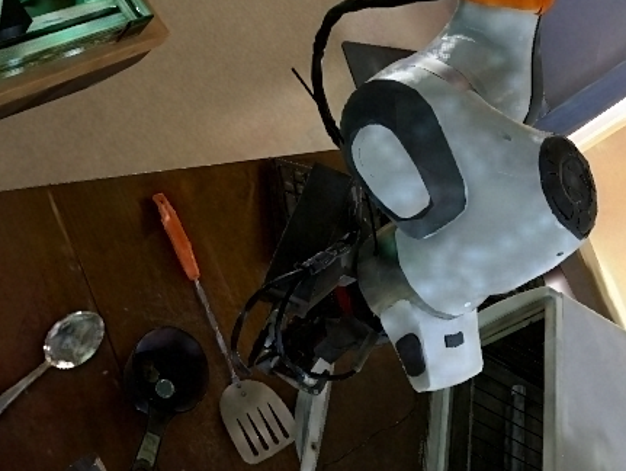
1. how far is the spoon at (73, 329) from the black cup at (180, 358) in real life
(in centimeters) Just the number.
11.3
2. I want to know how far the spot at pixel (188, 387) is from the spot at pixel (192, 26). (in centimeters) Just the number.
150.9
3. What distance is the black cup at (180, 358) from the camera at in centimeters? Just the number.
99.0
